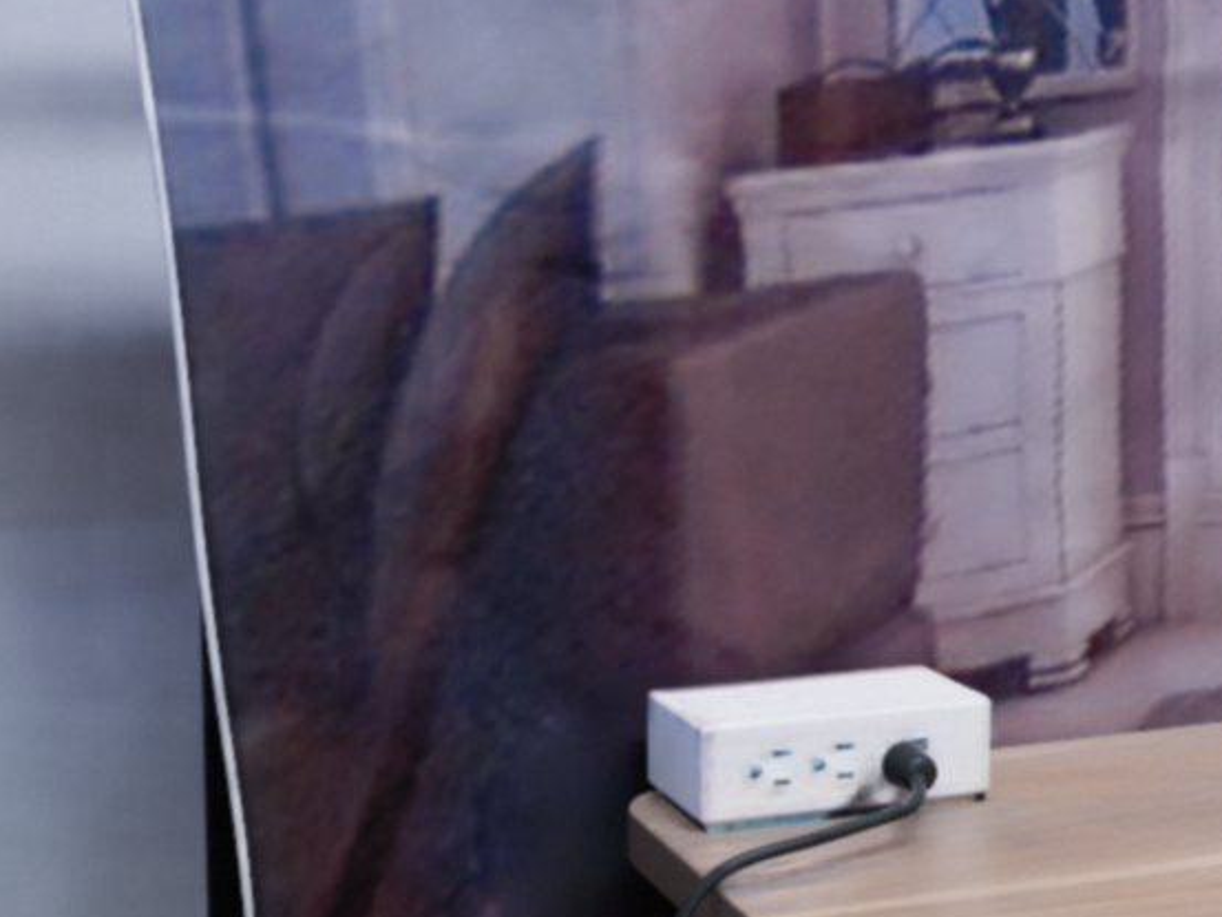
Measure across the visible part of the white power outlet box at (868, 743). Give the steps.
True span ≈ 15.5 cm
Endpoints: (647, 765), (989, 732)
Span in the image = √((989 - 647)² + (765 - 732)²) = 344 px
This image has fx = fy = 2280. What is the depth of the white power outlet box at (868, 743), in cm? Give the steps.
Depth = focal length × true span / span in the image = 2280 × 15.5 / 344 = 102.7 cm
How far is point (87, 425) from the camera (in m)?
1.62
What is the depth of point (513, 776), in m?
1.03
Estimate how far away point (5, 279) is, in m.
1.59
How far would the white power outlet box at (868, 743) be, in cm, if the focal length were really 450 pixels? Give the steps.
Depth = focal length × true span / span in the image = 450 × 15.5 / 344 = 20.3 cm
